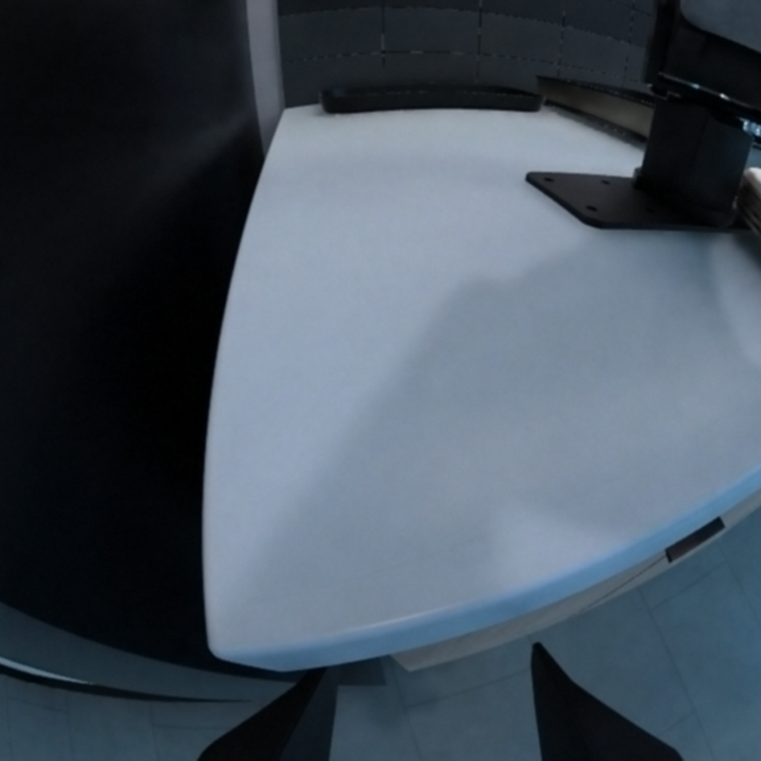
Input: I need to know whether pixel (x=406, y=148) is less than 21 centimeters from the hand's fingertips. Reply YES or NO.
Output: NO
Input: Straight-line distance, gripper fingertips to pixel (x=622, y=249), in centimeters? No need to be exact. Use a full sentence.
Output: Measured at the fingertips, my distance to pixel (x=622, y=249) is 18 centimeters.
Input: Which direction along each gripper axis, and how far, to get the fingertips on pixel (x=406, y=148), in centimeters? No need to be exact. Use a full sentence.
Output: The hand-frame displacement from the fingertips to pixel (x=406, y=148) is 2 centimeters left, 27 centimeters up and 10 centimeters forward.
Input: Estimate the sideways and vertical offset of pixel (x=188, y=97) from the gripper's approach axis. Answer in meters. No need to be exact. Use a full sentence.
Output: In the gripper's frame, pointing the fingers straight at pixel (x=188, y=97) calls for a shift of 0.15 meters left and 0.29 meters up.
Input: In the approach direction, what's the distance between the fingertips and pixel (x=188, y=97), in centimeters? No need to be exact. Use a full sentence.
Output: The axial distance from the jaws to pixel (x=188, y=97) is 3 centimeters.
